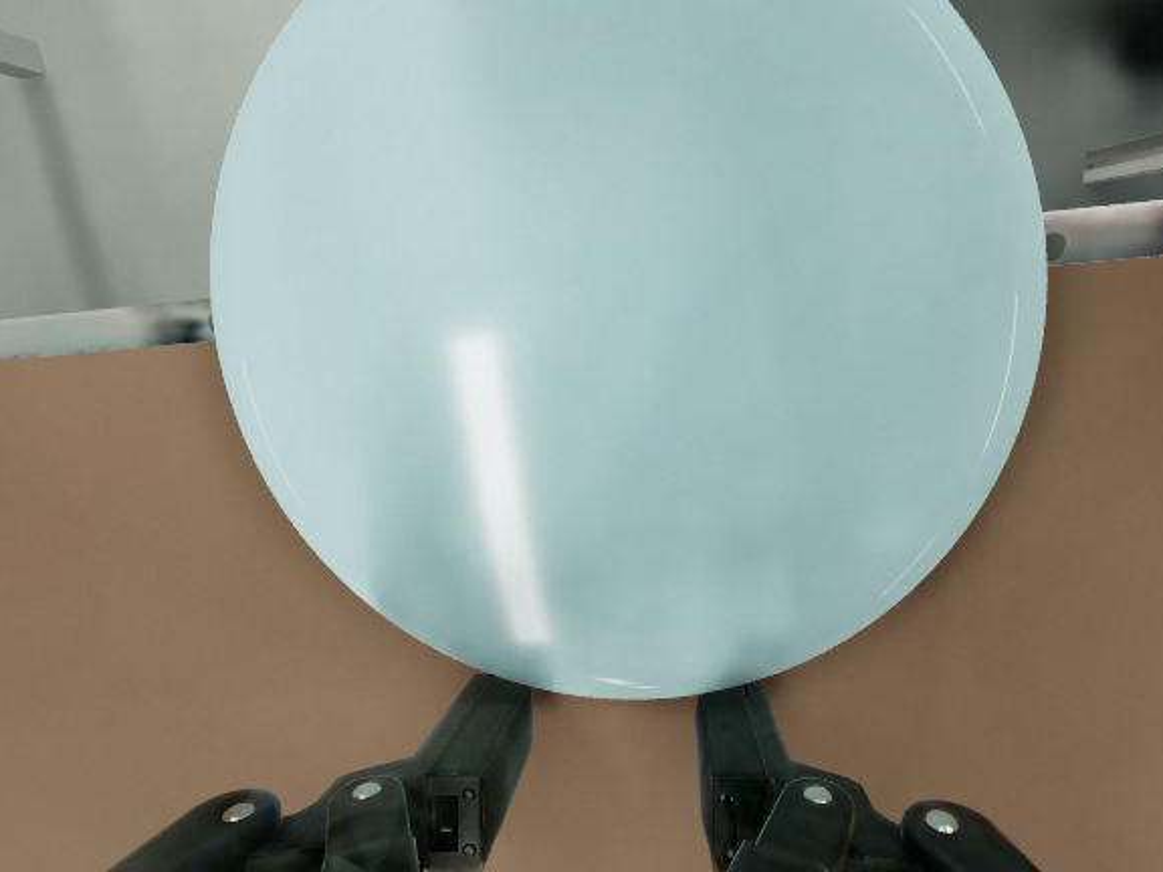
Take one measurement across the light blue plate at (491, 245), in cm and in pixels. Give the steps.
True span ≈ 16.3 cm
Edge pixels: (218, 349), (1041, 349)
Span in the image = 1041 − 218 = 823 px
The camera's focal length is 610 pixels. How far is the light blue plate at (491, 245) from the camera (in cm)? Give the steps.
Distance from the camera = focal length × true span ÷ span in the image = 610 × 16.3 ÷ 823 = 12.1 cm
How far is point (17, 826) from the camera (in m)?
0.193
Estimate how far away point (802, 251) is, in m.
0.115
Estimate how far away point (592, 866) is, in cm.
19.0
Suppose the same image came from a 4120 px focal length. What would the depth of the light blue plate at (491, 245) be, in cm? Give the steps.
Distance from the camera = focal length × true span ÷ span in the image = 4120 × 16.3 ÷ 823 = 81.6 cm
